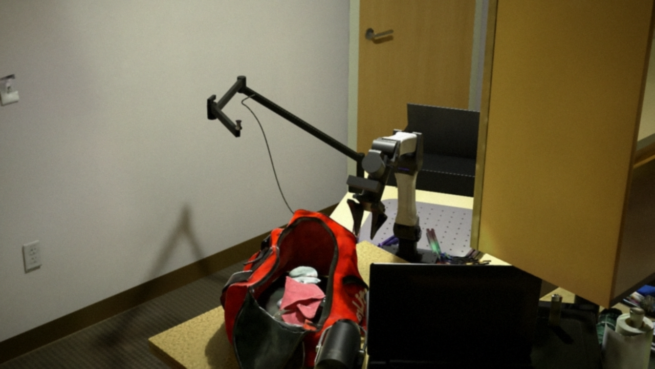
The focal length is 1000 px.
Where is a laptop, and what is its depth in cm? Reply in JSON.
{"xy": [499, 306], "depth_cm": 207.9}
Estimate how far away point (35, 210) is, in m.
3.981
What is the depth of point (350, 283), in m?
2.858
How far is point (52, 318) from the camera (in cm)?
421.0
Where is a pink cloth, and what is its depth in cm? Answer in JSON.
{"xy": [306, 300], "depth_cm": 284.9}
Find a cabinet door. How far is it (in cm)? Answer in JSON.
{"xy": [490, 11], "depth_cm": 179.4}
